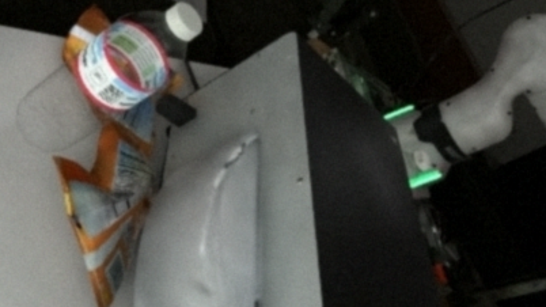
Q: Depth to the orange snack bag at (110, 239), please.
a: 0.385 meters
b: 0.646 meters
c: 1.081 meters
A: a: 0.385 meters
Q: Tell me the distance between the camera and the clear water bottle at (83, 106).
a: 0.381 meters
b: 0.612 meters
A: a: 0.381 meters
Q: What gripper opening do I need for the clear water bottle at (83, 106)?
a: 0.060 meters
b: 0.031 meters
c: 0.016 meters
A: a: 0.060 meters
